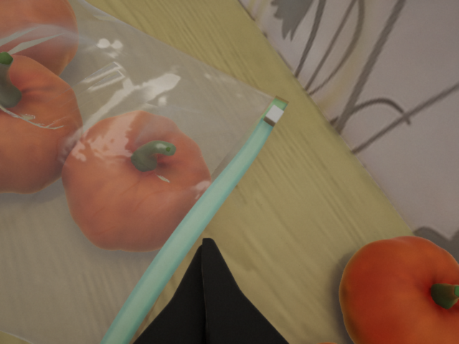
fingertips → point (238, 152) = 11.3cm
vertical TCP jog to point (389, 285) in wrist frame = 7.5cm down
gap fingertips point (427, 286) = 15.7cm
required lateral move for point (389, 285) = right
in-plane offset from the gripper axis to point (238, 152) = 1.9cm right; 2.0cm down
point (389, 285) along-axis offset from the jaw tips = 5.0cm
